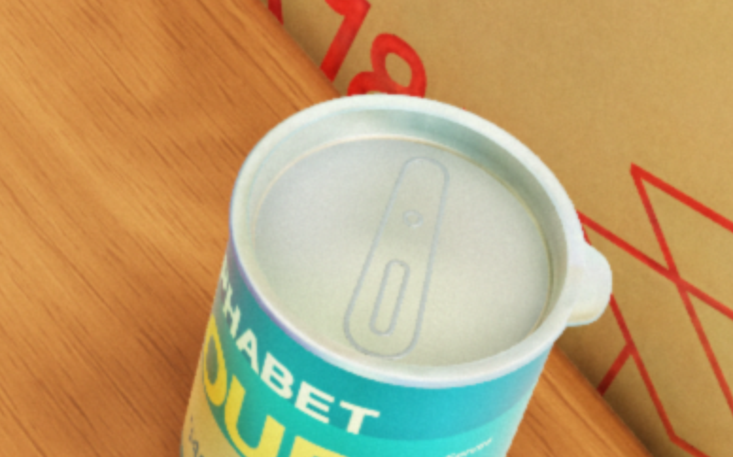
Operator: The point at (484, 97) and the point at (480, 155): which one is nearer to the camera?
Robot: the point at (480, 155)
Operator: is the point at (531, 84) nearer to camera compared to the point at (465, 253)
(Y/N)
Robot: N
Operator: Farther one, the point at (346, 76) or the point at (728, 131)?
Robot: the point at (346, 76)
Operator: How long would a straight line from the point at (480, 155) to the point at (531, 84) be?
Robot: 67 mm
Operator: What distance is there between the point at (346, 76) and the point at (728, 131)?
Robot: 119 mm
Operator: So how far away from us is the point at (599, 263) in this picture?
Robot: 405 mm
